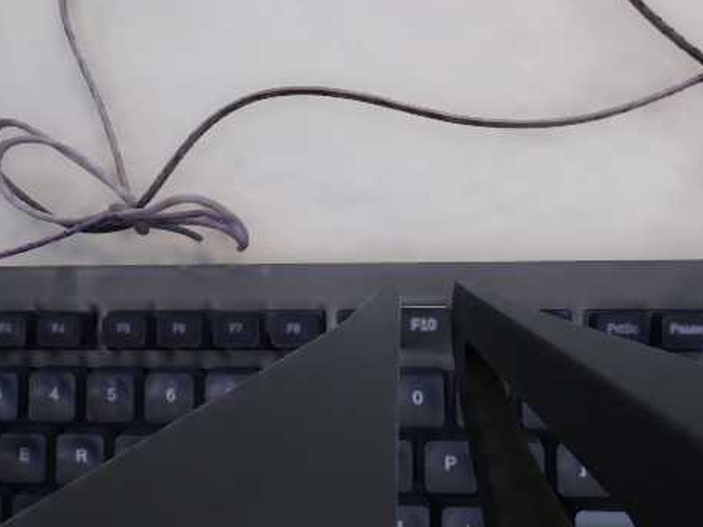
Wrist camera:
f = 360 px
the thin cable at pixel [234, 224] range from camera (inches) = 4.5
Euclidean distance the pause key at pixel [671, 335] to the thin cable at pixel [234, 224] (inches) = 5.2
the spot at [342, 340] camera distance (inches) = 1.6
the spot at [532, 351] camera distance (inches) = 1.6
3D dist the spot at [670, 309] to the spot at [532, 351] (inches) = 3.8
